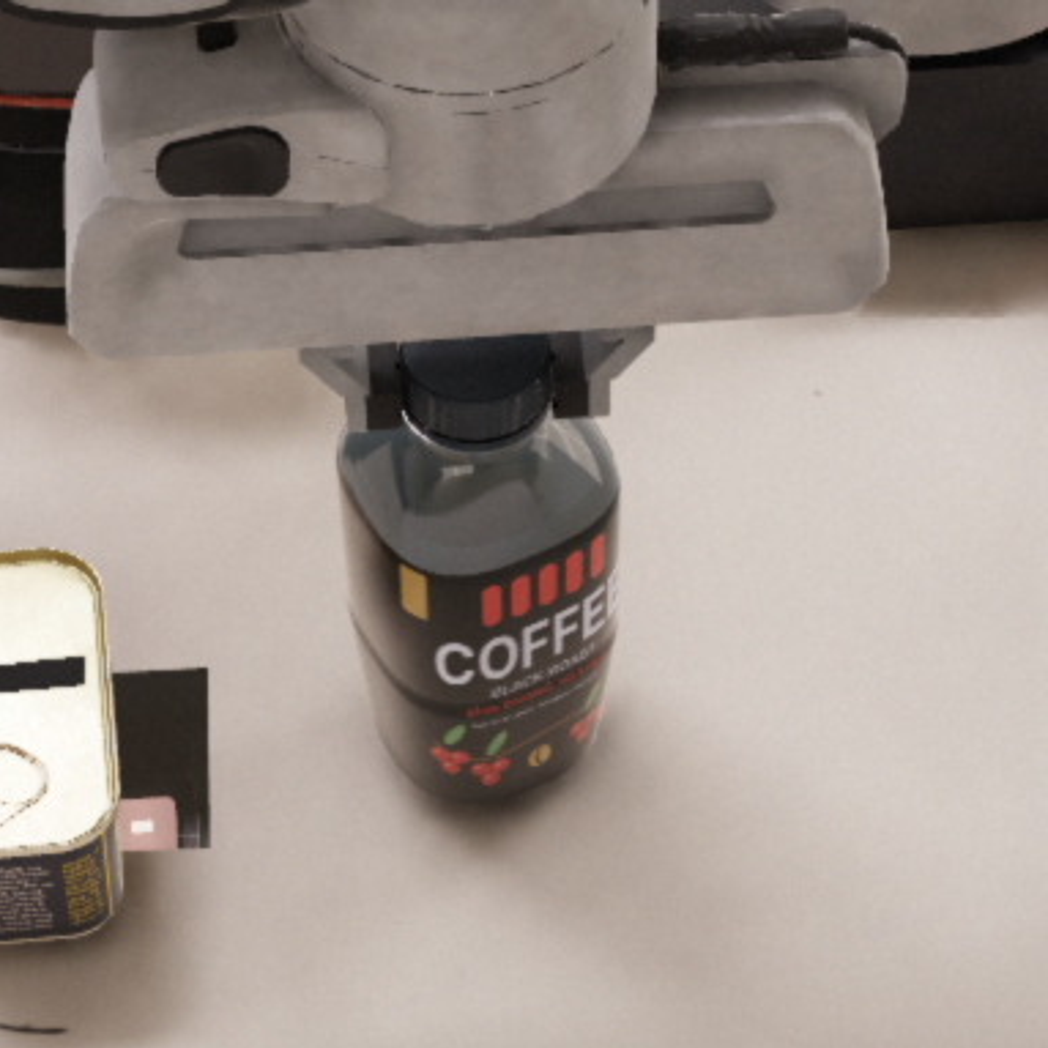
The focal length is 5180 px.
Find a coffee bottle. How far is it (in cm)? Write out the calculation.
Location: (477, 641)
Opposite edges: (347, 612), (617, 597)
Span in the image = √((617 - 347)² + (612 - 597)²) = 270 px
Actual span ≈ 7.3 cm
Distance = focal length · actual span / span in the image = 5180 · 7.3 / 270 = 140.1 cm
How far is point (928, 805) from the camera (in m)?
1.41
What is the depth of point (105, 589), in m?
1.47
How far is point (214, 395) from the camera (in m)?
1.51
